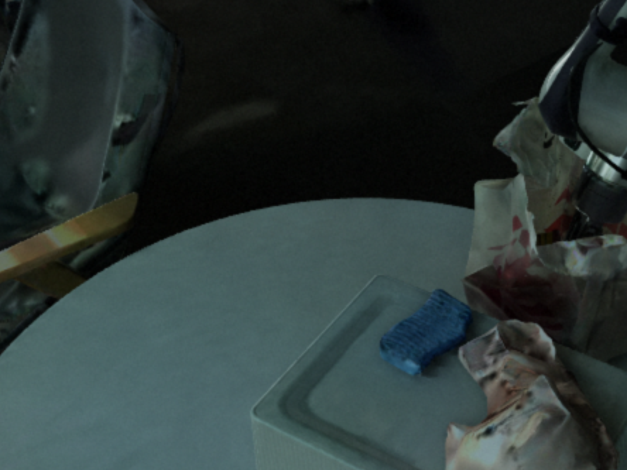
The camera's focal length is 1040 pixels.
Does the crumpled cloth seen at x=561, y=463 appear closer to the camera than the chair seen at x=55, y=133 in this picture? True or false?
true
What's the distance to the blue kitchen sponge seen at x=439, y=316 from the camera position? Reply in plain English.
The depth of the blue kitchen sponge seen at x=439, y=316 is 1.19 m.
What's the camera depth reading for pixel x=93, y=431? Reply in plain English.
Pixel x=93, y=431 appears at a camera distance of 1.33 m.
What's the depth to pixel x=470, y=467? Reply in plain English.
The range from the camera to pixel x=470, y=467 is 0.99 m.
